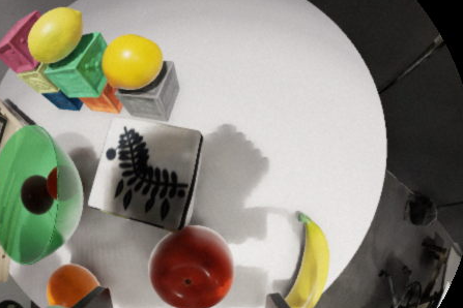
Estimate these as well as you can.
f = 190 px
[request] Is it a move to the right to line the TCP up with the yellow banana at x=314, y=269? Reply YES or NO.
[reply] YES.
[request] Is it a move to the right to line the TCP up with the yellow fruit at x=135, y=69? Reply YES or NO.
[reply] NO.
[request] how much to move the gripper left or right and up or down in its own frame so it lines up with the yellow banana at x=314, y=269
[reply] Right by 4.9 inches and down by 0.8 inches.
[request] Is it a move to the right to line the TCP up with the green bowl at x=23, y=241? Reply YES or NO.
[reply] NO.
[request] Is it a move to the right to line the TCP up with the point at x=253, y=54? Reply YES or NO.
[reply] YES.
